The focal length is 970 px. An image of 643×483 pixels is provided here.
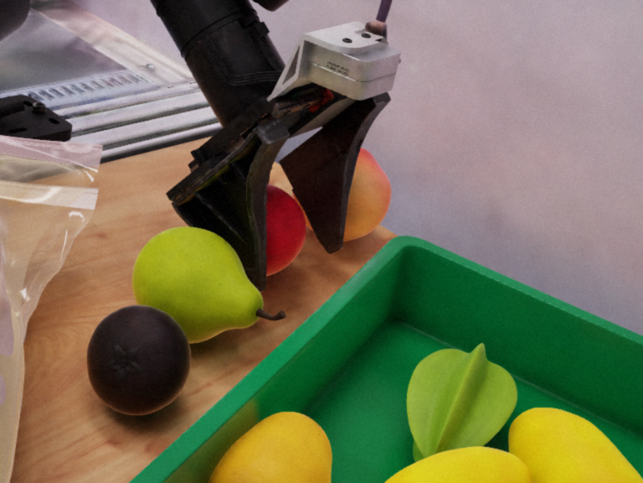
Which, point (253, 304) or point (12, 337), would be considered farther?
point (253, 304)

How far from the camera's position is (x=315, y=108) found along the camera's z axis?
621 millimetres

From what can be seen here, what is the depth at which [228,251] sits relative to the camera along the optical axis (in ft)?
1.924

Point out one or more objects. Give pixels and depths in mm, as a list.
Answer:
- dark round fruit (143, 337): 512 mm
- green fruit (453, 392): 538 mm
- green pear (198, 267): 567 mm

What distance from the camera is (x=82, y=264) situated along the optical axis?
652 mm

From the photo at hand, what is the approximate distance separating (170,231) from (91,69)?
1.309ft

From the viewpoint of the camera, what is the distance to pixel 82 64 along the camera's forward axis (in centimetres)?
93.4

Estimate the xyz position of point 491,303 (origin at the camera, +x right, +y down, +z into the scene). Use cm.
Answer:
(11.1, 4.0, 63.4)

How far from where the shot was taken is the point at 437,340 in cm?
65.9

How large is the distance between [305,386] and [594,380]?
19.6 cm

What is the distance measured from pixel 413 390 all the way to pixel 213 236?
15.2 centimetres

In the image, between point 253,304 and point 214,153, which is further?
point 214,153

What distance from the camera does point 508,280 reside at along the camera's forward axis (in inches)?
24.81

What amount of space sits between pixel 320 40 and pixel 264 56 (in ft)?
0.241

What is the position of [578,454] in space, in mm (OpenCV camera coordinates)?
(134, 110, 502)

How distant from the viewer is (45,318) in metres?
0.595

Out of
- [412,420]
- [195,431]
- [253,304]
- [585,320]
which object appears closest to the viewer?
[195,431]

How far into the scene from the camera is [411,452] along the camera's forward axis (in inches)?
21.93
